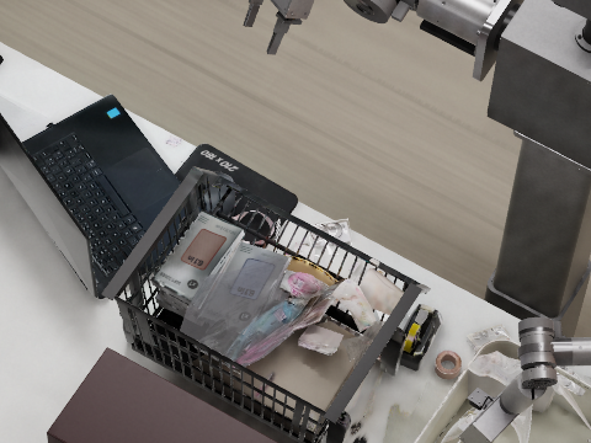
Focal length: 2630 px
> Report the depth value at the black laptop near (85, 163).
4.71 metres.
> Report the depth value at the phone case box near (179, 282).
4.43 metres.
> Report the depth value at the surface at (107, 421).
4.27 metres.
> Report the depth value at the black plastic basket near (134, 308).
4.31 metres.
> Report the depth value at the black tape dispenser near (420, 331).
4.58 metres.
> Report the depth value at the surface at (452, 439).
4.49 metres.
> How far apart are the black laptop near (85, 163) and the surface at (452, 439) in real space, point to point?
0.83 metres.
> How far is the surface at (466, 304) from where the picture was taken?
4.62 metres.
